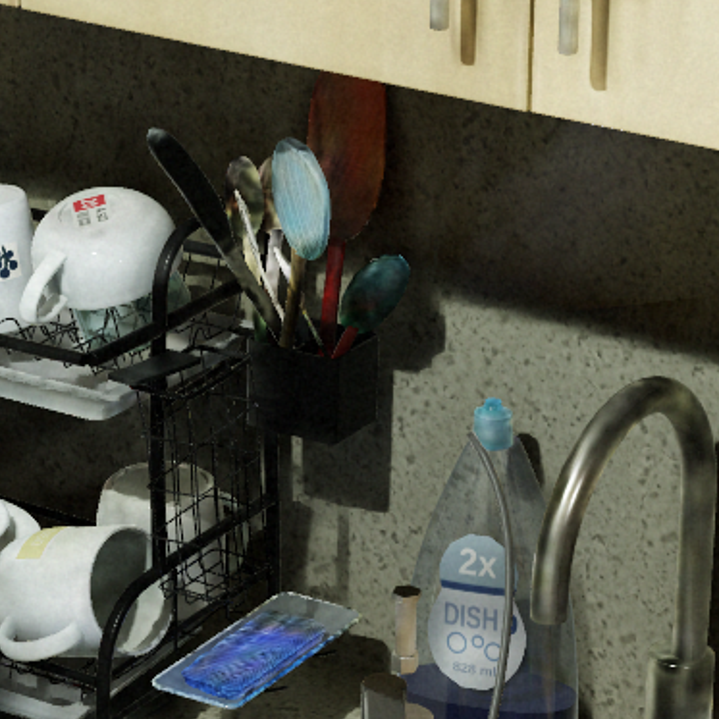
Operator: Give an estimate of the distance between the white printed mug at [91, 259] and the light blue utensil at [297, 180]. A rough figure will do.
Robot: 17 cm
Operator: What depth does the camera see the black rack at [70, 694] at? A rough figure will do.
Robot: 246 cm
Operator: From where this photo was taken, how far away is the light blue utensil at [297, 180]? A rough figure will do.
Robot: 226 cm
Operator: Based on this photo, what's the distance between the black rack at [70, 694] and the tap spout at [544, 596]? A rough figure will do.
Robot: 47 cm
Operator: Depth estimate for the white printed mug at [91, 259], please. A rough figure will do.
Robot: 234 cm
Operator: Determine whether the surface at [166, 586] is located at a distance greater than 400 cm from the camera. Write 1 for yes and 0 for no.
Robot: 0
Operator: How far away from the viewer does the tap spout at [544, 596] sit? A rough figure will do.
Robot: 214 cm
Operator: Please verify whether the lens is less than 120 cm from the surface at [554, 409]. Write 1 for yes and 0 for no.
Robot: 0
